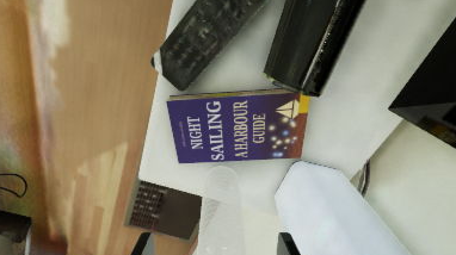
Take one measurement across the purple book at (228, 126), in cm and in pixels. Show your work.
Actual size ~ 19.1 cm
Edge pixels: (171, 129), (306, 122)
Size in pixels = sqrt((306 - 171)**2 + (129 - 122)**2) = 135 px
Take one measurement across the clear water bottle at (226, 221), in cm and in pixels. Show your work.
Actual size ~ 5.5 cm
Edge pixels: (200, 221), (243, 221)
Size in pixels = 243 - 200 = 43 px
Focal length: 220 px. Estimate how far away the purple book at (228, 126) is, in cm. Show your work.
Depth = focal length * actual size / size in pixels = 220 * 19.1 / 135 = 31.1 cm
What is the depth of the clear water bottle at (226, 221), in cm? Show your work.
Depth = focal length * actual size / size in pixels = 220 * 5.5 / 43 = 28.1 cm
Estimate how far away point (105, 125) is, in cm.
103.4
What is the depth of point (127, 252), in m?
1.56
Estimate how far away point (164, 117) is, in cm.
33.6
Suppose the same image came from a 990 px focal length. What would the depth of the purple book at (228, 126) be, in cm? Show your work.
Depth = focal length * actual size / size in pixels = 990 * 19.1 / 135 = 140.1 cm
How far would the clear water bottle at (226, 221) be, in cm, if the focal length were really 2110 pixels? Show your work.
Depth = focal length * actual size / size in pixels = 2110 * 5.5 / 43 = 269.9 cm
